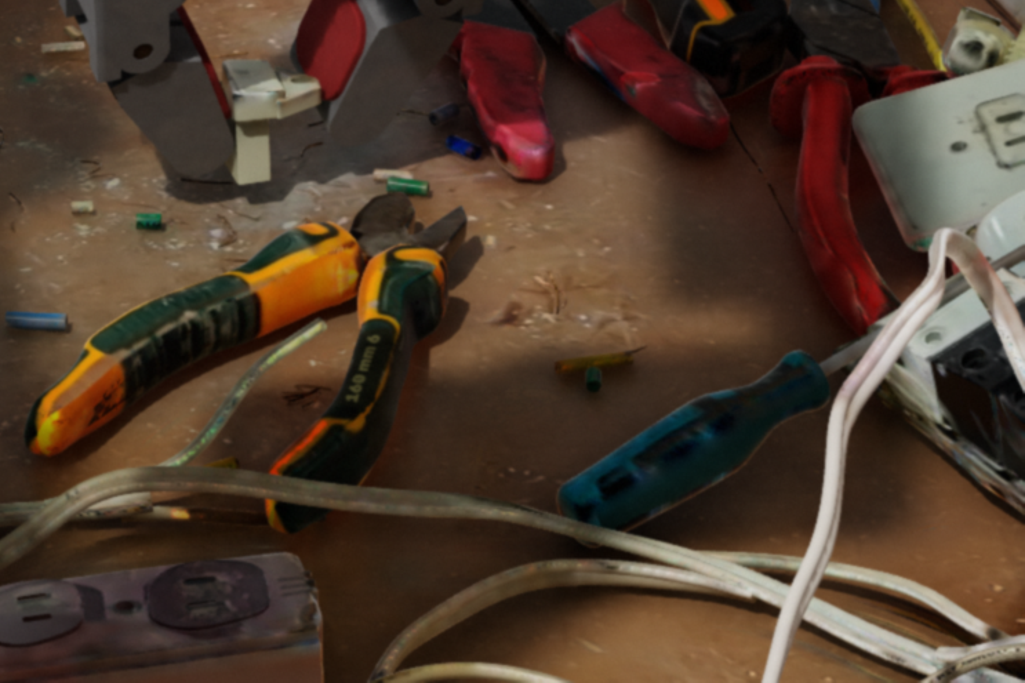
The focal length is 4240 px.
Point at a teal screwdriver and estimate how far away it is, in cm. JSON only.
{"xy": [718, 418], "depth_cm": 109.2}
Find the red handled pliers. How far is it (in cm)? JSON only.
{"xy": [838, 13], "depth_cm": 130.5}
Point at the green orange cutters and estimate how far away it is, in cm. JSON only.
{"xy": [137, 355], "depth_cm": 113.6}
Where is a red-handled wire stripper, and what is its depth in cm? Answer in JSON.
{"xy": [690, 116], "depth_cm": 126.8}
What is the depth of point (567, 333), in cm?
118.3
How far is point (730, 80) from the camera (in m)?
1.292
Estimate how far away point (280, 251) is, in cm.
117.3
